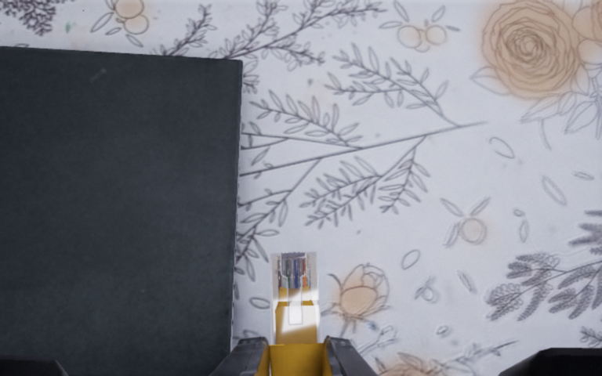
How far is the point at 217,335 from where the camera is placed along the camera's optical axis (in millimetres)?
175

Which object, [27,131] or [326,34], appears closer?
[27,131]

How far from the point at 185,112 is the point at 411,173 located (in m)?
0.084

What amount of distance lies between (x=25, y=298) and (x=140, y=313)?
0.033m

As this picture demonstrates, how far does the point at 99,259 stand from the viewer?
17.6 cm

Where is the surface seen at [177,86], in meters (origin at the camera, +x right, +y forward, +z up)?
(-0.039, 0.189, 0.032)

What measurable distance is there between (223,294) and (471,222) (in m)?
0.095

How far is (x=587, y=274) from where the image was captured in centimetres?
21.6

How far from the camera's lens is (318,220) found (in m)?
0.211

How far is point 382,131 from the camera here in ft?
0.721

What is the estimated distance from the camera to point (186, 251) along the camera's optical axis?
179 mm

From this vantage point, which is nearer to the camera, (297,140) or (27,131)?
(27,131)

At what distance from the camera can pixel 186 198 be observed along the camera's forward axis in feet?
0.598

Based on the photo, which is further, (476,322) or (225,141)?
(476,322)

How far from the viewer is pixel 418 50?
228 mm

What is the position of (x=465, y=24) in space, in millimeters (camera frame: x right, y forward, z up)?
(63, 231, 63)

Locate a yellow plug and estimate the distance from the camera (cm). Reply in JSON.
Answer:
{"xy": [291, 272], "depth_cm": 14.2}
